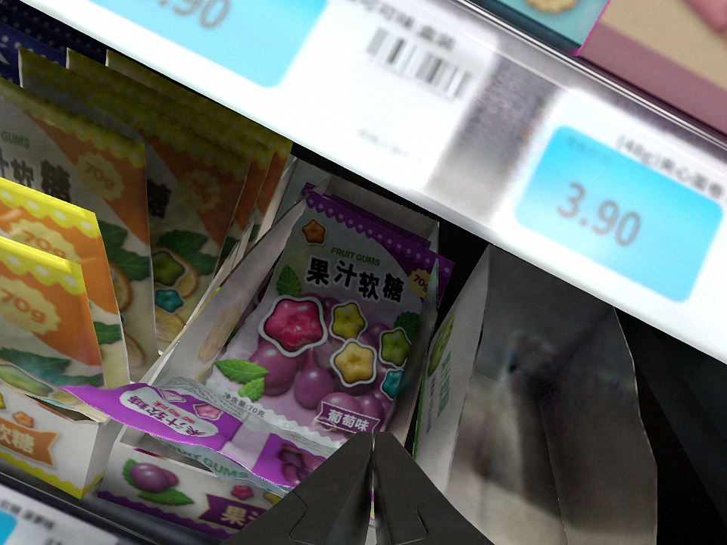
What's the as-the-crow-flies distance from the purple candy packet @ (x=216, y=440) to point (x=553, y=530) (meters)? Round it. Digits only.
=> 0.22
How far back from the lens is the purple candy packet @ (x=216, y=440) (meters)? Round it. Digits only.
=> 0.16
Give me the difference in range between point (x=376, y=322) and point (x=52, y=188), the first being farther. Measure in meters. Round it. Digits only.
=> 0.10
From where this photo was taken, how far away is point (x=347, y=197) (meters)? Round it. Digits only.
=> 0.35
